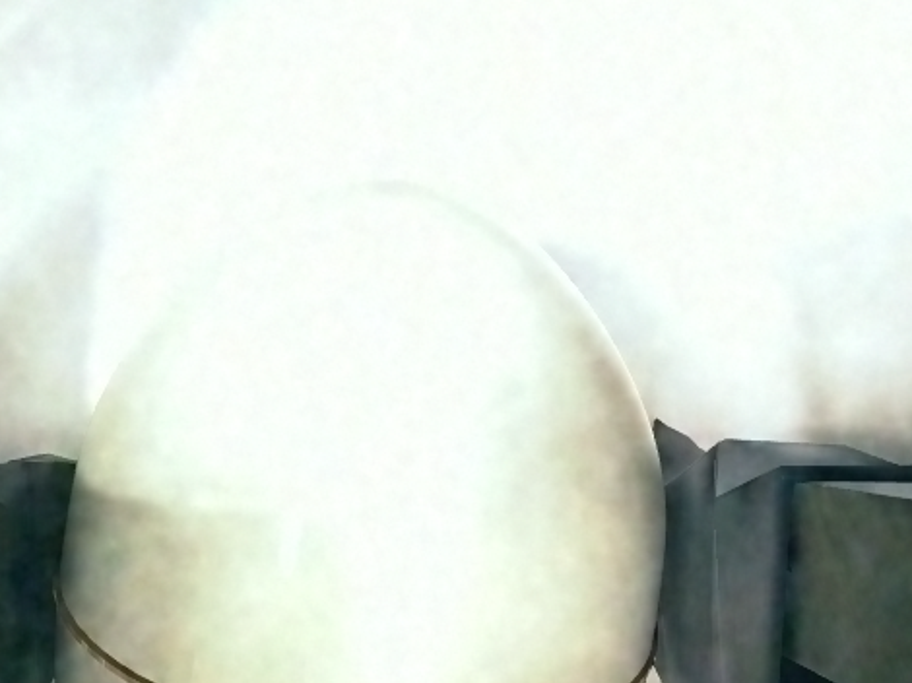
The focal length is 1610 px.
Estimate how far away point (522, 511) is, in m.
0.088
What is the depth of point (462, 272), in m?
0.092
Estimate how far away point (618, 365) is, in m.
0.097
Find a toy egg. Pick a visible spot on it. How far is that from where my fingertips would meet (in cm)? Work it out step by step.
Where the fingertips would meet: pixel (359, 494), depth: about 11.6 cm
Toy egg: pixel (474, 550), depth: about 8.7 cm
Ahead = object depth - fingertip depth = 8.7 - 11.6 = -2.9 cm
Right of the fingertips: about 0.6 cm
Down from the fingertips: about 0.0 cm
Distance = sqrt(ahead^2 + right^2 + down^2) = sqrt((-2.9)^2 + 0.6^2 + 0.0^2) = 3.0 cm
